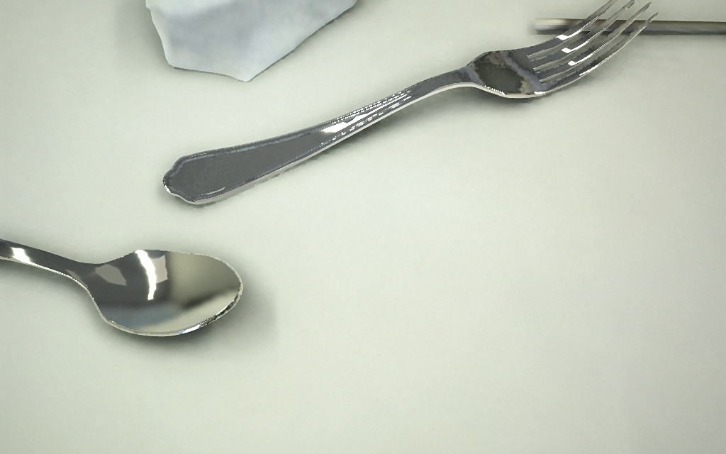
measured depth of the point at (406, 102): 0.481 m
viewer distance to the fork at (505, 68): 0.491 m
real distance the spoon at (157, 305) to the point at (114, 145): 0.075 m
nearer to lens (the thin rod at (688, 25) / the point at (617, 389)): the point at (617, 389)
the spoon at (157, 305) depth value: 0.456 m
